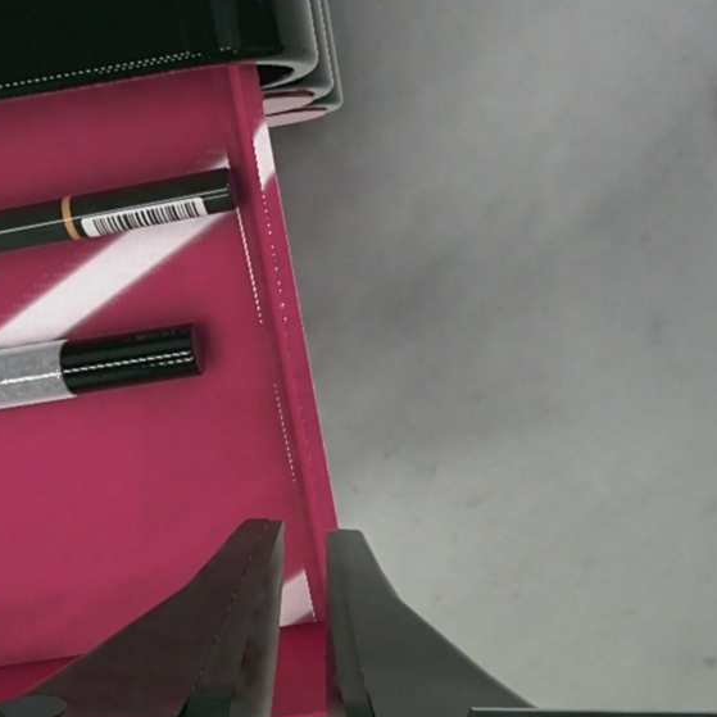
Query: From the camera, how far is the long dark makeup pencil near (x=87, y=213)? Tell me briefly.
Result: Roughly 227 millimetres.
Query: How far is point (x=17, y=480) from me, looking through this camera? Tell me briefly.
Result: About 251 millimetres from the camera.
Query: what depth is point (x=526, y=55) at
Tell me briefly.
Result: 353 millimetres, roughly.
